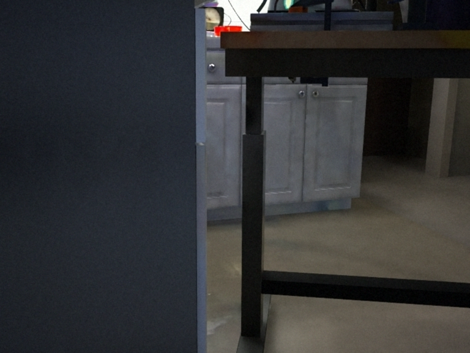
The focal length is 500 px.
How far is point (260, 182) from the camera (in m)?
1.254
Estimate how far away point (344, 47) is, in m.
0.915
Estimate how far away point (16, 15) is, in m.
0.503
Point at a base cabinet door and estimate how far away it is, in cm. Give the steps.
Pixel: (320, 106)
Endpoints: (332, 199), (336, 84)
Size in the image = sqrt((336 - 332)^2 + (199 - 84)^2) = 115 px
Physical size: about 60.8 cm
Distance = focal length * physical size / size in the image = 500 * 60.8 / 115 = 264.3 cm
